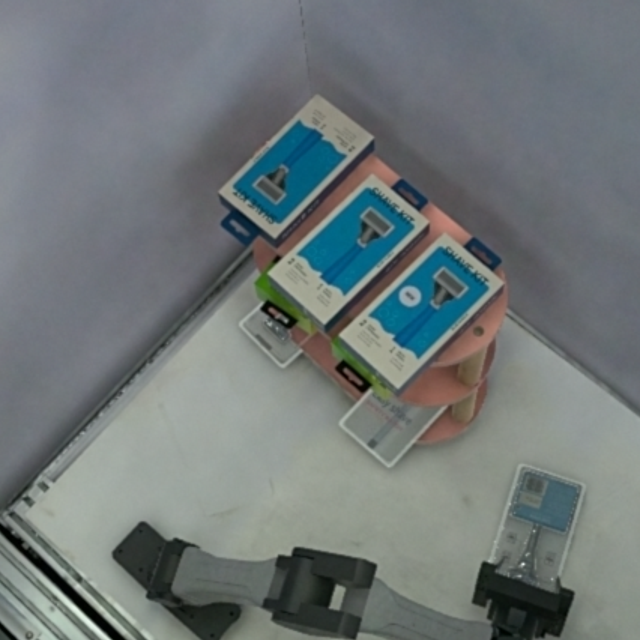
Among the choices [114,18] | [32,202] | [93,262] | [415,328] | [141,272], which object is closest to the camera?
[114,18]

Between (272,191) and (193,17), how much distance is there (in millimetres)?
262

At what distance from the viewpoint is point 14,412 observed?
182.0 centimetres

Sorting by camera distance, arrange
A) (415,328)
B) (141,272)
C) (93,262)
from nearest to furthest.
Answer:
(415,328) < (93,262) < (141,272)

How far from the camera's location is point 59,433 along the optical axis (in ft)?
6.566

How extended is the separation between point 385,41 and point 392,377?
0.413 metres

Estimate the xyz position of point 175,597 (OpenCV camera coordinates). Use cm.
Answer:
(-19.2, 36.6, 175.8)

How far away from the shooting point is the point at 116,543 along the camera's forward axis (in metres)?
1.932

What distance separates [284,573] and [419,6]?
0.687m

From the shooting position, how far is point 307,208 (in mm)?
1680

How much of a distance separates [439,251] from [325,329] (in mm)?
172

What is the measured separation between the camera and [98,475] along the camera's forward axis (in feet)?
6.462

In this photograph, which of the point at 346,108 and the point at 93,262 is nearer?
the point at 93,262

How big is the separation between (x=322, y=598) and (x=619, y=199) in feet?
1.888

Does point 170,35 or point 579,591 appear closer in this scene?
point 170,35

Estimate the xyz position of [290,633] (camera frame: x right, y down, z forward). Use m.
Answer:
(-0.041, 0.441, 1.873)

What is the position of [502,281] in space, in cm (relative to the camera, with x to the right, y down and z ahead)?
(22.3, -4.7, 162.5)

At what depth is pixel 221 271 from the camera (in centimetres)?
211.6

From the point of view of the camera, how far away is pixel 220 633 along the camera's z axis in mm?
1855

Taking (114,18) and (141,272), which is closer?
(114,18)

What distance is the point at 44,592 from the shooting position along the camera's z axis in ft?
6.303

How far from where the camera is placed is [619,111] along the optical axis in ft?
4.438

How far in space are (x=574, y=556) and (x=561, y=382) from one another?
0.261m
